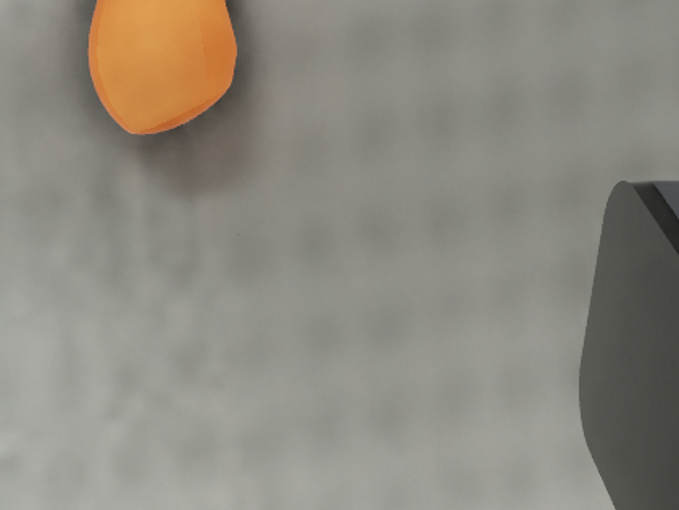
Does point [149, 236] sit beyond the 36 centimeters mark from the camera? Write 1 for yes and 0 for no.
0

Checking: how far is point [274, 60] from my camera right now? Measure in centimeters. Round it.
17 centimeters

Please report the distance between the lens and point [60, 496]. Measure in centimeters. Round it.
18 centimeters

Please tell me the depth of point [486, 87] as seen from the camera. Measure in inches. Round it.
7 inches

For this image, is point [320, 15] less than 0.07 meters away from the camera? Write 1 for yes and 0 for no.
0

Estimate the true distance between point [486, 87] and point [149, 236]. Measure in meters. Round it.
0.04 meters

